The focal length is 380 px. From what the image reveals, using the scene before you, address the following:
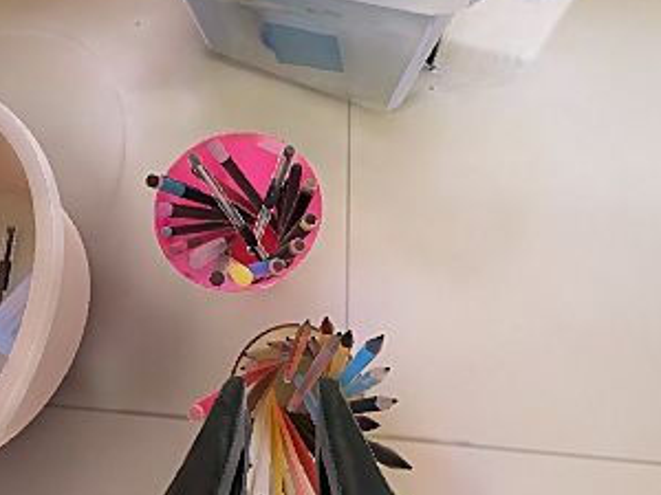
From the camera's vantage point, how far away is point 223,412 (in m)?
0.080

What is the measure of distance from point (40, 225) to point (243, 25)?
275 millimetres

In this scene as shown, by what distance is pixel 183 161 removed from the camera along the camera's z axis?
0.260 m

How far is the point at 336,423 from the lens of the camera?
81 mm

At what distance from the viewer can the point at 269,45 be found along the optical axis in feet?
1.248

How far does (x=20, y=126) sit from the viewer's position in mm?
241

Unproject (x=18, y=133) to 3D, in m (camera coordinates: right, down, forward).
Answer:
(-0.230, -0.084, 0.237)

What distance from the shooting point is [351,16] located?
307mm

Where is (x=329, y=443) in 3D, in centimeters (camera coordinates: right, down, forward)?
(-0.2, 3.6, 7.6)

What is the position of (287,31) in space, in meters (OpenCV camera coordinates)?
(-0.048, -0.213, 0.350)

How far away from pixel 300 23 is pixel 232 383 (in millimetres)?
342

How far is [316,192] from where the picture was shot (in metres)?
0.263

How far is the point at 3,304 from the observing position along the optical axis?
0.334m

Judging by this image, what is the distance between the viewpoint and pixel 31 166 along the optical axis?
0.760 feet
